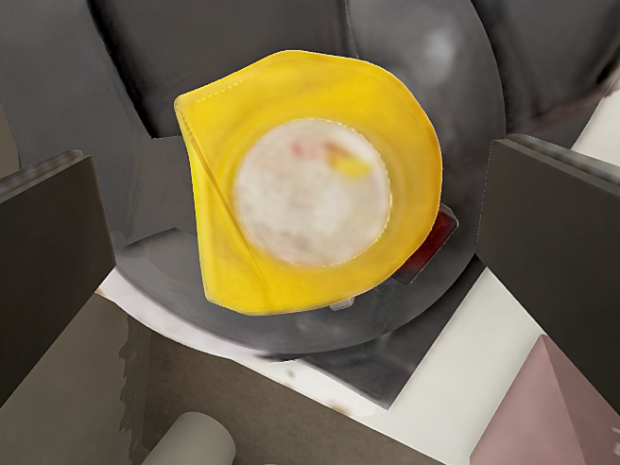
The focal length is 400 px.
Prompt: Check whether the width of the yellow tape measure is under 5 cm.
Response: No.

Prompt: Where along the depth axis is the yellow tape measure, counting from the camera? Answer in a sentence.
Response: The yellow tape measure sits 12.6 cm from the camera.

